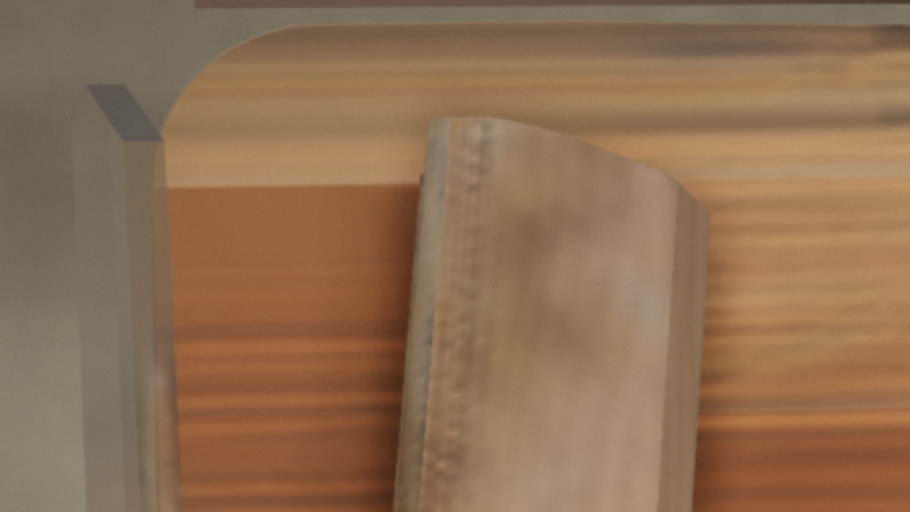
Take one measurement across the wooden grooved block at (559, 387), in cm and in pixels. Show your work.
True size ≈ 3.2 cm
Endpoints: (404, 374), (699, 399)
Apparent size = √((699 − 404)² + (399 − 374)²) = 296 px
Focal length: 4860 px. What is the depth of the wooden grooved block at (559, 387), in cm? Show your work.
Distance from the camera = focal length × true size ÷ apparent size = 4860 × 3.2 ÷ 296 = 52.5 cm
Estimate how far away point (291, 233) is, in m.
0.559
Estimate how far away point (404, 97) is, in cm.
56.5
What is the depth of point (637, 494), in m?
0.523
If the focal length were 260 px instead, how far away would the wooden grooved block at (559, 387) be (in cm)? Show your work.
Distance from the camera = focal length × true size ÷ apparent size = 260 × 3.2 ÷ 296 = 2.8 cm
